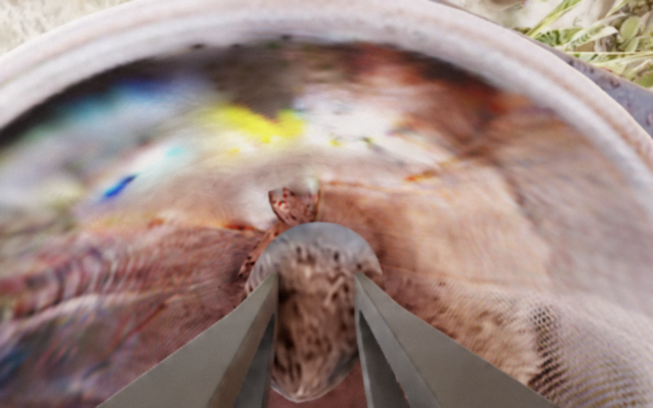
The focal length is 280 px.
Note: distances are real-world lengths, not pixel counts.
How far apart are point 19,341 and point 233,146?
0.078 metres

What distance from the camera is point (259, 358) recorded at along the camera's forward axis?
0.092 m

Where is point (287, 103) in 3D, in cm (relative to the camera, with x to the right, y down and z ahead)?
(-1.0, -2.6, 7.2)

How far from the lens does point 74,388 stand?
88 millimetres

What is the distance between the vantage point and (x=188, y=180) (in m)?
0.104

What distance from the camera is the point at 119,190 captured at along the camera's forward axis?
79 mm

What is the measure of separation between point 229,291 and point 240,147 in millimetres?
87

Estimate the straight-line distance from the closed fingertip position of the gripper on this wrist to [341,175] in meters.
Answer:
0.054

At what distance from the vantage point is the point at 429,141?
0.261ft

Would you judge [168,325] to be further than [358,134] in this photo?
Yes

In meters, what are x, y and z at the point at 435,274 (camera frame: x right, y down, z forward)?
(0.053, 0.035, 0.137)

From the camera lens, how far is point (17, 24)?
0.748m

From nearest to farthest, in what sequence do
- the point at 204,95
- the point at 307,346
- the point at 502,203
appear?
1. the point at 204,95
2. the point at 502,203
3. the point at 307,346

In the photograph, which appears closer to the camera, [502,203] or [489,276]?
[502,203]

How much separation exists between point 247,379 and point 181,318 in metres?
0.062

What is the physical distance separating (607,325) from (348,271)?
0.075m

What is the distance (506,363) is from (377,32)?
0.120 m

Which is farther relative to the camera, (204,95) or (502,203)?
(502,203)

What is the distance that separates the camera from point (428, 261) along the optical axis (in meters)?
0.140

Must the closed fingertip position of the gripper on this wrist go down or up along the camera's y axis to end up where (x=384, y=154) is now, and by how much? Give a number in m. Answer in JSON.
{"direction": "up", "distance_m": 0.052}

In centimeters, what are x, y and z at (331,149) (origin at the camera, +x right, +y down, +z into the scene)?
(0.2, -2.2, 11.5)

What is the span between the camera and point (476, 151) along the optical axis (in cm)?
7.1

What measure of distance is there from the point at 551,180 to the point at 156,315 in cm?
14.6

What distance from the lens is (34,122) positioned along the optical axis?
45mm

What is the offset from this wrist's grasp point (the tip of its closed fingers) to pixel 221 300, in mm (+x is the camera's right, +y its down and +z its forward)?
(-52, 19, 37)

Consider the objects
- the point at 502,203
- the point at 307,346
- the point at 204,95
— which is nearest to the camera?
the point at 204,95

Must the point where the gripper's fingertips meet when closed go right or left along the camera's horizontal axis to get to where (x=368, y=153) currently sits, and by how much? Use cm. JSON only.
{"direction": "right", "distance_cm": 2.1}
